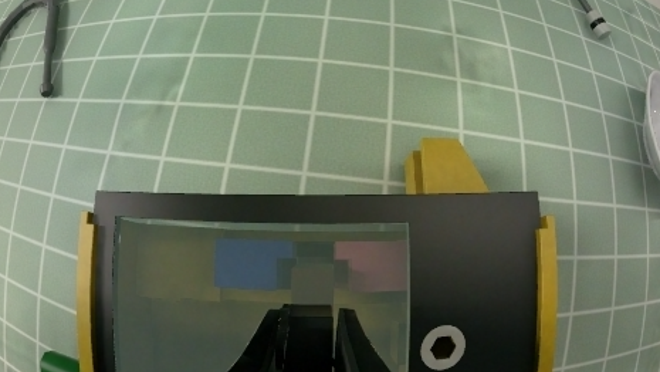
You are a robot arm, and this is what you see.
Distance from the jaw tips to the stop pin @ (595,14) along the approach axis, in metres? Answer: 0.165 metres
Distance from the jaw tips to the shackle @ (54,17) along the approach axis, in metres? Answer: 0.185 metres
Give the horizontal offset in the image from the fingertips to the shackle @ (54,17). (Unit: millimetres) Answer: left 257 millimetres
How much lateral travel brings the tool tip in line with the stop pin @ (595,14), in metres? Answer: right 0.269 metres
